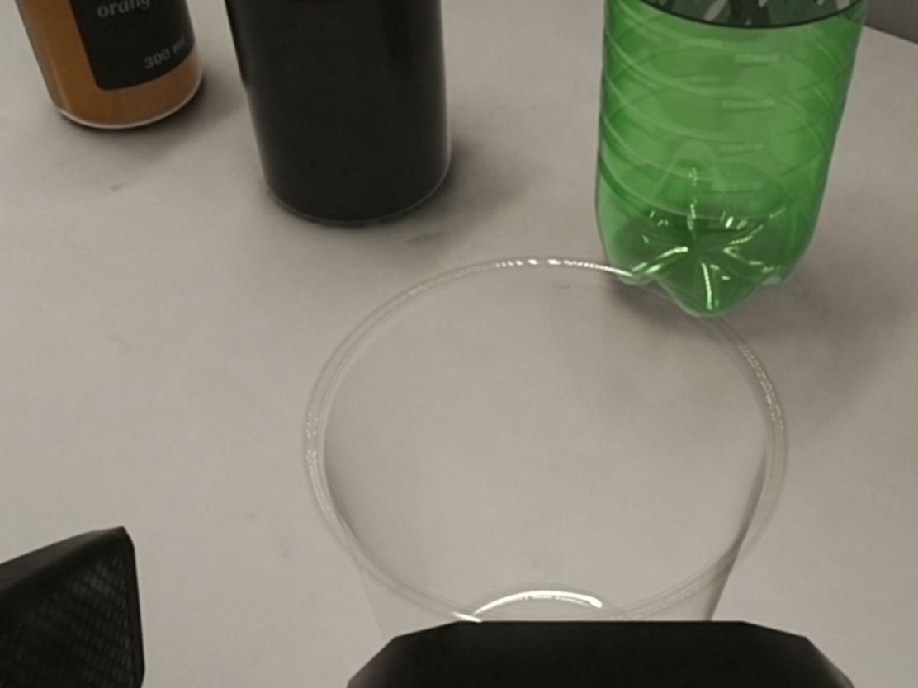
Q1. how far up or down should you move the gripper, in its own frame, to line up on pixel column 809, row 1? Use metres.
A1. Move the gripper 0.076 metres up.

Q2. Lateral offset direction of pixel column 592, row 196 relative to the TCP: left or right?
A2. Easy: right.

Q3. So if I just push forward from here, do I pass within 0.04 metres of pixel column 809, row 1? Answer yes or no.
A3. no

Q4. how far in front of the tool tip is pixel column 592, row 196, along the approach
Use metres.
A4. About 0.232 metres along the axis.

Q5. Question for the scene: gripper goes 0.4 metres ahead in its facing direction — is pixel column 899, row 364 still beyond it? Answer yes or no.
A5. no

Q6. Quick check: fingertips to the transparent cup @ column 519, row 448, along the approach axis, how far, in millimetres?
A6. Looks like 92 millimetres.

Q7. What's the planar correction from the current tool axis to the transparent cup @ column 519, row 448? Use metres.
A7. You'd move 0.005 metres left and 0.012 metres down.

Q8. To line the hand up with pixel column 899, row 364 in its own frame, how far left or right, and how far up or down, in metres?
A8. It's 0.096 metres right and 0.014 metres down.

